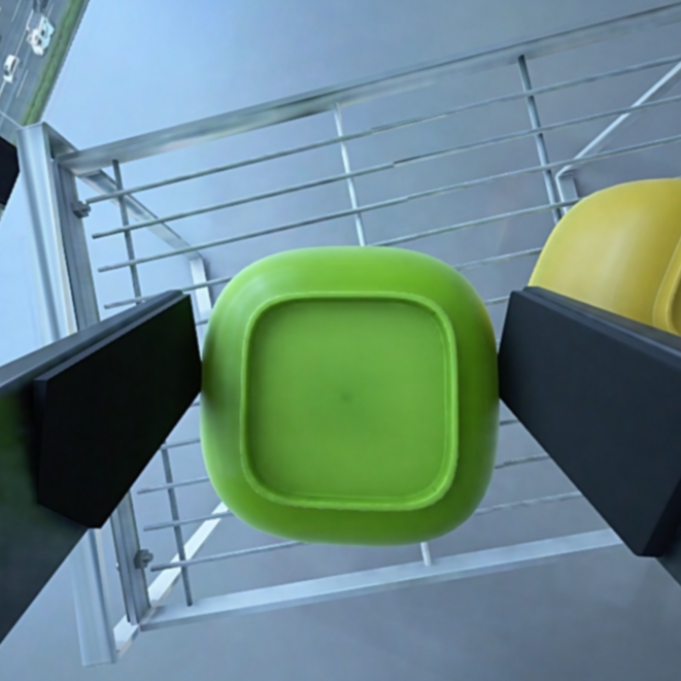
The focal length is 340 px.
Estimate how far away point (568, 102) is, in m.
0.291
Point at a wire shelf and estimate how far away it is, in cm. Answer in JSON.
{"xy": [47, 216], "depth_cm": 13.3}
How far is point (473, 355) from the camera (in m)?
0.080
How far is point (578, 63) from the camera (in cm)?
29.2
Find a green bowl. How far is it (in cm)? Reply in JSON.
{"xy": [296, 365], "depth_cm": 8.1}
